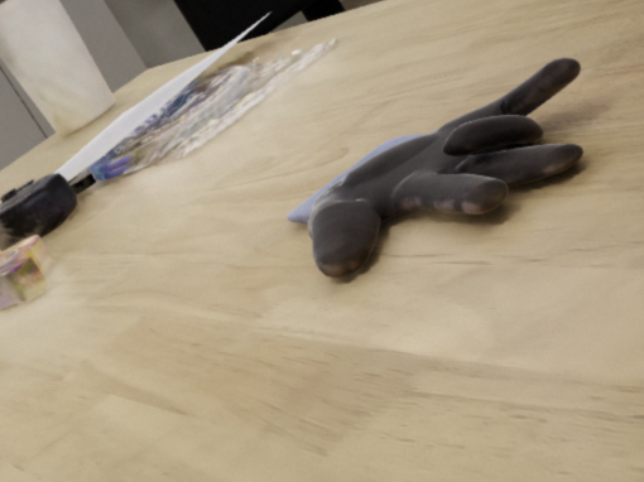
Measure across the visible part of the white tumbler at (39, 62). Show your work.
Actual size ≈ 7.6 cm
Endpoints: (15, 78), (80, 37)
Size in the image = √((80 − 15)² + (78 − 37)²) = 77 px
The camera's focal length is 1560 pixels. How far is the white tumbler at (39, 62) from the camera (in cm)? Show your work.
Depth = focal length × actual size ÷ size in the image = 1560 × 7.6 ÷ 77 = 154.0 cm
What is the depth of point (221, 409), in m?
0.576
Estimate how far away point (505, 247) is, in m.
0.559
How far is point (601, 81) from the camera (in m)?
0.679
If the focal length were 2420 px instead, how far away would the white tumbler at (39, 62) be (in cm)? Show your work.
Depth = focal length × actual size ÷ size in the image = 2420 × 7.6 ÷ 77 = 238.9 cm
